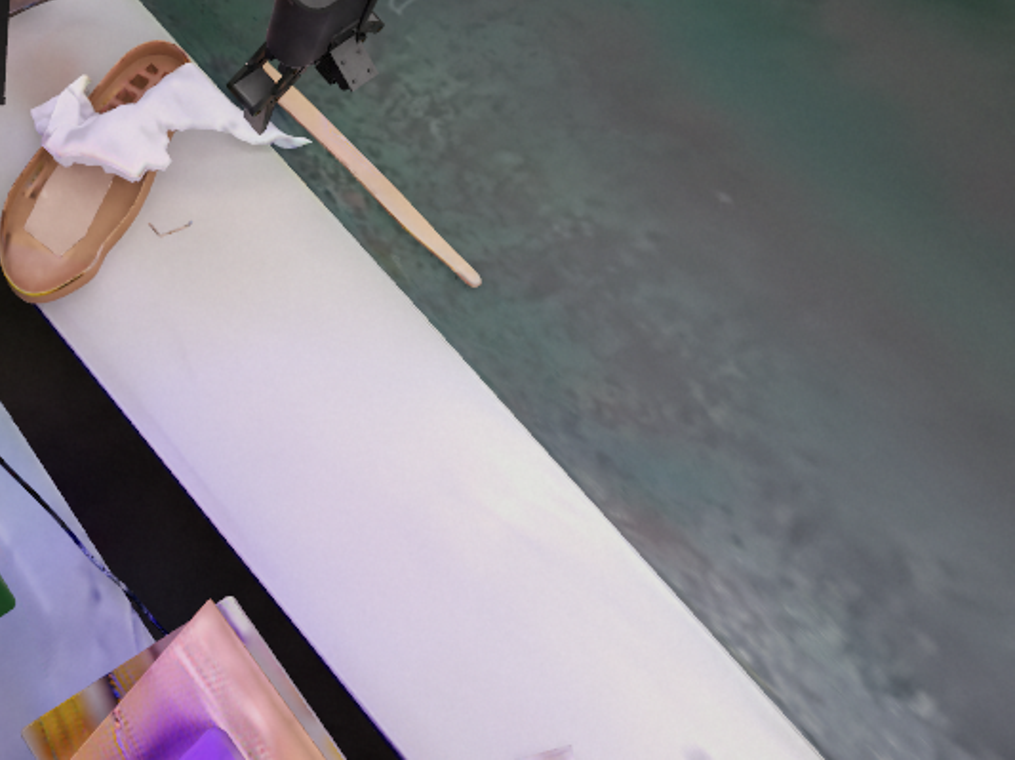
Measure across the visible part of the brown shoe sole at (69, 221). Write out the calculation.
Actual span: about 10.0 cm
Edges: (13, 183), (111, 249)
Apparent span = sqrt((111 - 13)^2 + (249 - 183)^2) = 118 px
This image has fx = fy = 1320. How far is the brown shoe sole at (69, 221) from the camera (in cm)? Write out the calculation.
Distance = focal length * actual span / apparent span = 1320 * 10.0 / 118 = 111.9 cm
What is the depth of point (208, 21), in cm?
126.9
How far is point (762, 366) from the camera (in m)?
1.168
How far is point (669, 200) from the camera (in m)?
1.229
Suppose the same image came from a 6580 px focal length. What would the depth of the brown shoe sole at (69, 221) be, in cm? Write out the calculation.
Distance = focal length * actual span / apparent span = 6580 * 10.0 / 118 = 557.6 cm
